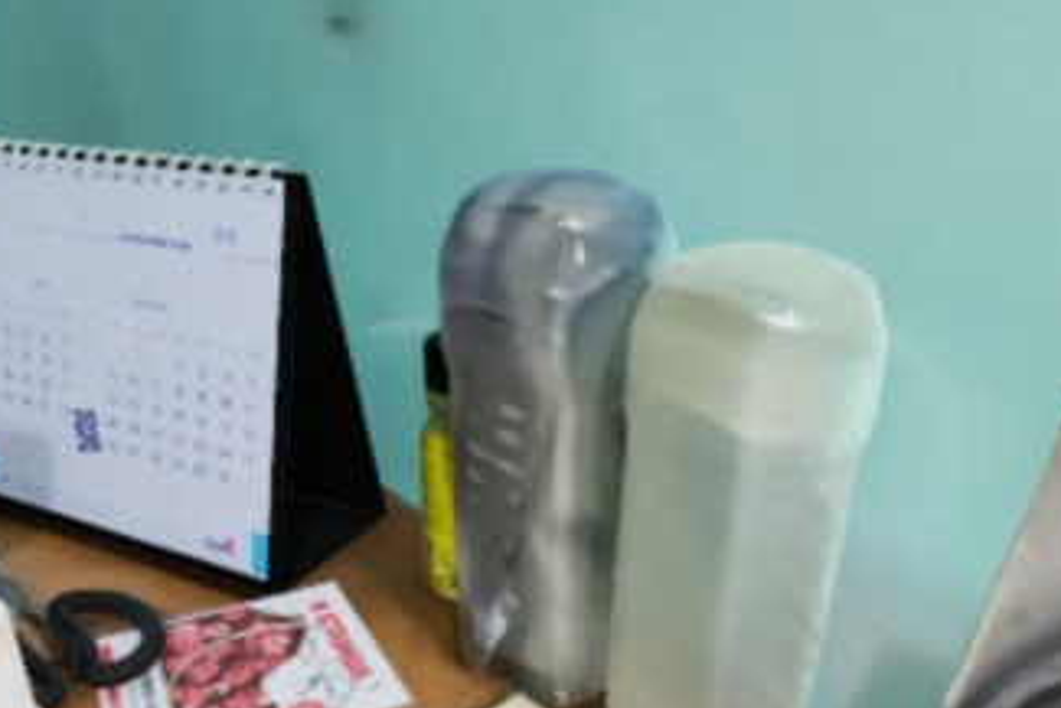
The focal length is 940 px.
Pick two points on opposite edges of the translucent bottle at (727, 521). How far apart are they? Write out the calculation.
True size ≈ 6.6 cm
Opposite edges: (624, 500), (841, 544)
Size in pixels = √((841 − 624)² + (544 − 500)²) = 221 px
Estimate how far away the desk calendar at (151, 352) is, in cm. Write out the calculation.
True size ≈ 18.8 cm
Opposite edges: (144, 153), (160, 561)
Size in pixels = √((160 − 144)² + (561 − 153)²) = 408 px
Depth = focal length × true size / size in pixels = 940 × 18.8 / 408 = 43.3 cm
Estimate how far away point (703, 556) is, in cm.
26.9
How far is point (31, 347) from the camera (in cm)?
46.9
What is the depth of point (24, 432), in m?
0.482
